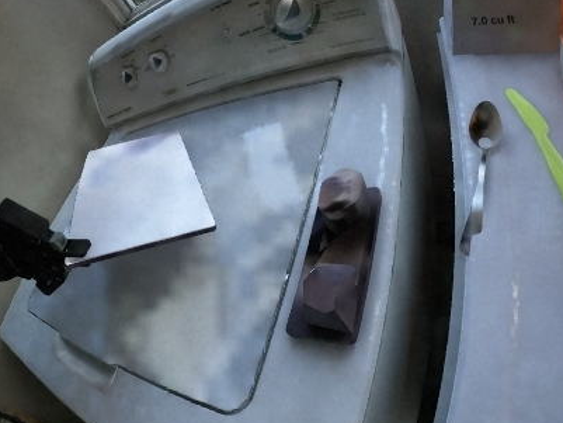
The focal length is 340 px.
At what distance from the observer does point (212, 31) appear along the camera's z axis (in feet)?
1.664

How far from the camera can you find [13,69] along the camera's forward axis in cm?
55.4

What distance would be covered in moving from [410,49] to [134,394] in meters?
0.852

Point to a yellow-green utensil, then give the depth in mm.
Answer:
(562,170), 227 mm

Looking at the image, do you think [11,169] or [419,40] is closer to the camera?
[11,169]

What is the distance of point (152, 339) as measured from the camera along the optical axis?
0.314 m

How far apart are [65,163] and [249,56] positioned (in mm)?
532

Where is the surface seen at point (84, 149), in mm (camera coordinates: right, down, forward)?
(-500, -161, 750)

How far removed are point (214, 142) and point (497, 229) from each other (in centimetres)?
38.2

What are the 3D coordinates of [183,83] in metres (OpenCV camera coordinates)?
(-0.182, -0.241, 0.582)

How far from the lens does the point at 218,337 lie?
286 millimetres

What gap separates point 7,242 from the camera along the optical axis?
266 millimetres

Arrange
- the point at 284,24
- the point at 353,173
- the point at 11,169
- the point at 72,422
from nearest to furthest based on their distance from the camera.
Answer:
the point at 353,173, the point at 284,24, the point at 11,169, the point at 72,422

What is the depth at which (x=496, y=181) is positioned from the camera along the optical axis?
0.259 metres

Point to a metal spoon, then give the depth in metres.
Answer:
(478, 128), 0.294 metres

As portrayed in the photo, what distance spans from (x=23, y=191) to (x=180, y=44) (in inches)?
18.86

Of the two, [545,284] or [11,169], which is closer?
[545,284]

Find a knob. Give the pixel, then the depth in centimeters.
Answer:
(285, 11), 41.8 centimeters

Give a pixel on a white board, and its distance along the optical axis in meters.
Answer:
(163, 179), 0.392 meters

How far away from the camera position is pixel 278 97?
0.490 meters

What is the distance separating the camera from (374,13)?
395 millimetres
